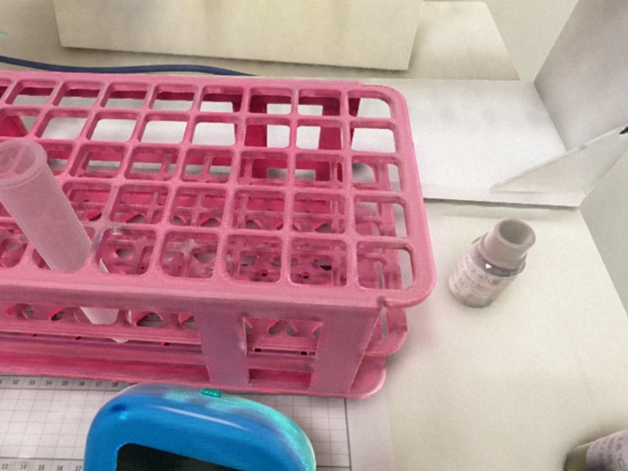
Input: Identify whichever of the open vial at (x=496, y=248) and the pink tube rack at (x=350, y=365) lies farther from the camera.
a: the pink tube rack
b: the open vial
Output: b
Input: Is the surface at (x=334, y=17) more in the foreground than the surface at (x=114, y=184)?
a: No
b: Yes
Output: a
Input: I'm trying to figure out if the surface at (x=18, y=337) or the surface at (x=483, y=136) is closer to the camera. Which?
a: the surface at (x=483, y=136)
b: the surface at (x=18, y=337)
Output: b
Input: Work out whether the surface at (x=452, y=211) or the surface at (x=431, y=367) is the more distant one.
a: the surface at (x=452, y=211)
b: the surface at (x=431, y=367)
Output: a
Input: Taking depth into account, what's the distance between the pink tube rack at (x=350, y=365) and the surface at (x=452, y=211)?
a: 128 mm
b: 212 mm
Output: a
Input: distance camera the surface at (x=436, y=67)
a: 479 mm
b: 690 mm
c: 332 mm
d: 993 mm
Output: c
